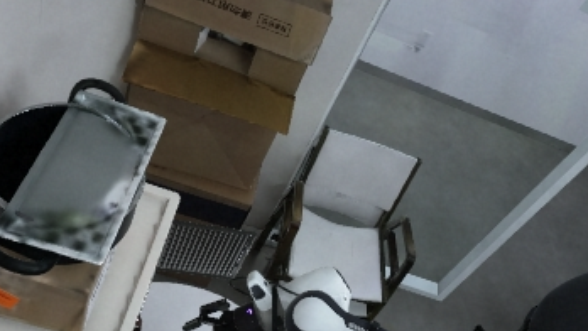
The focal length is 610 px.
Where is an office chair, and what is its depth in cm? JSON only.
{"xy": [566, 326], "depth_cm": 246.1}
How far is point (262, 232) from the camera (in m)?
3.011
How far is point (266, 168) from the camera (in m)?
2.779
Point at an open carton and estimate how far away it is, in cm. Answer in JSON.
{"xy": [249, 86], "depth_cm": 193.9}
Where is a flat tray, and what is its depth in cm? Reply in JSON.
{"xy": [100, 166], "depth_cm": 92.9}
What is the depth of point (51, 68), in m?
1.260
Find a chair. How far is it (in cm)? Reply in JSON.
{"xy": [343, 152], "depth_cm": 260.5}
